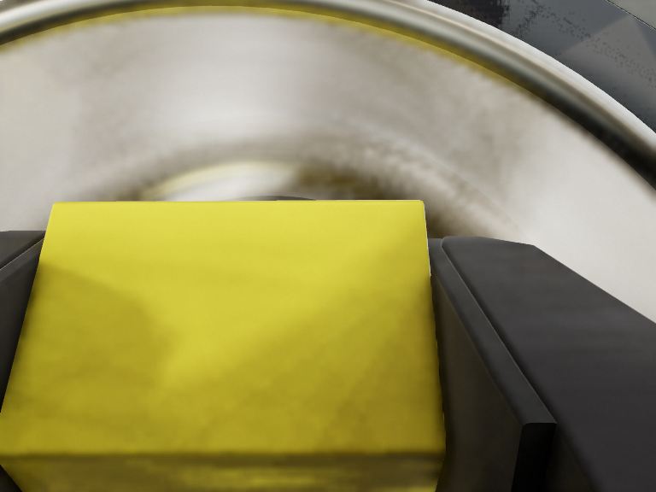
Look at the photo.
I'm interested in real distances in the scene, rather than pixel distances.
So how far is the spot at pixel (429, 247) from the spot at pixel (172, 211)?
That's roughly 2.7 centimetres.

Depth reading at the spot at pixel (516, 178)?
Close to 7.8 centimetres.

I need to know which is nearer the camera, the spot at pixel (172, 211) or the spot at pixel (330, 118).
The spot at pixel (172, 211), I think.

